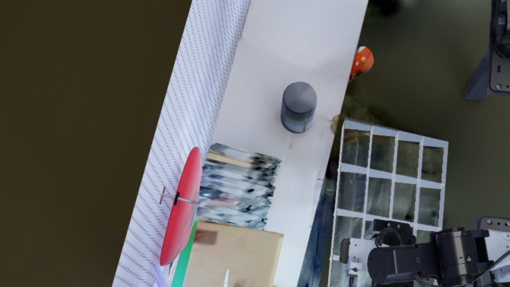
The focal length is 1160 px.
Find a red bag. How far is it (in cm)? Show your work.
Pixel: (191, 169)
Edge pixels: (170, 263), (199, 148)
Apparent size = √((199 - 170)² + (263 - 148)²) = 119 px
Real size ≈ 19.5 cm
Depth = focal length · real size / apparent size = 1160 · 19.5 / 119 = 190.1 cm
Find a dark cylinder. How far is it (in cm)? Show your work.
Pixel: (303, 113)
Edge pixels: (281, 105), (316, 109)
Apparent size = √((316 - 281)² + (109 - 105)²) = 35 px
Real size ≈ 6.6 cm
Depth = focal length · real size / apparent size = 1160 · 6.6 / 35 = 218.7 cm
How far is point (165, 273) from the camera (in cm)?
208.2
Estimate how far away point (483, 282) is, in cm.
216.4
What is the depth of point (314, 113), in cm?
225.9
